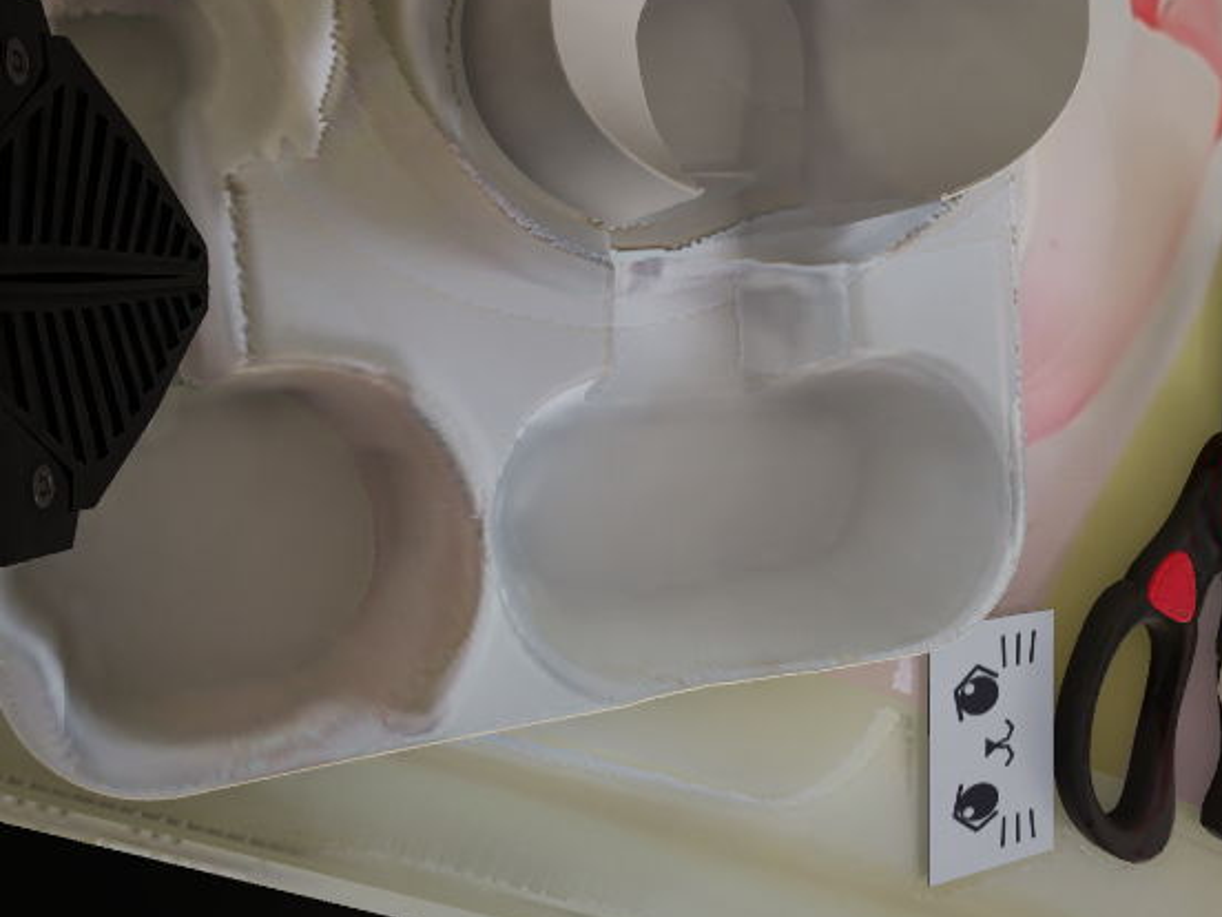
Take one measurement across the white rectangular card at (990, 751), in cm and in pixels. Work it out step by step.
True span ≈ 7.1 cm
Endpoints: (990, 618), (990, 868)
Span in the image = 868 - 618 = 250 px
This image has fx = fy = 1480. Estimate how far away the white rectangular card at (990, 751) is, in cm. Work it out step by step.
Distance = focal length × true span / span in the image = 1480 × 7.1 / 250 = 42.0 cm
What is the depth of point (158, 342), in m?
0.186
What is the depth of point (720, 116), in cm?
33.6
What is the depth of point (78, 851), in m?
0.679
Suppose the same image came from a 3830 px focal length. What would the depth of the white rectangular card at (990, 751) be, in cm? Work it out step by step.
Distance = focal length × true span / span in the image = 3830 × 7.1 / 250 = 108.8 cm
